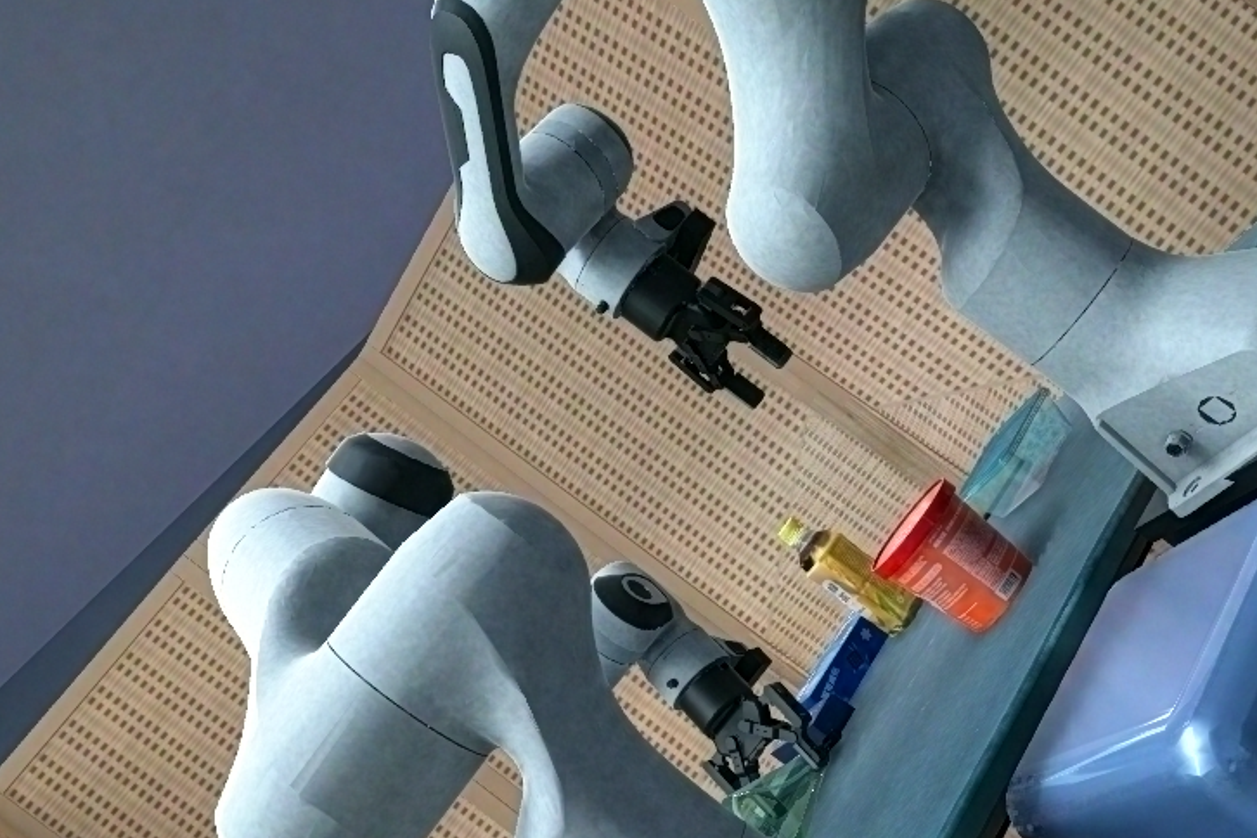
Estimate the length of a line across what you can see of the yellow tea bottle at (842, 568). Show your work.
Real span ≈ 18.0 cm
Endpoints: (797, 535), (912, 620)
Apparent span = √((912 − 797)² + (620 − 535)²) = 143 px
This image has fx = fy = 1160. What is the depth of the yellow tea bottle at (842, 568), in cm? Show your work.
Depth = focal length × real span ÷ apparent span = 1160 × 18.0 ÷ 143 = 146.0 cm
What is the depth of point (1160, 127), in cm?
158.9
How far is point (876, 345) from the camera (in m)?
1.866
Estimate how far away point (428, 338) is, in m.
2.133
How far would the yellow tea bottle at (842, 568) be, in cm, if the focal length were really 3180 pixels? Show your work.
Depth = focal length × real span ÷ apparent span = 3180 × 18.0 ÷ 143 = 400.3 cm
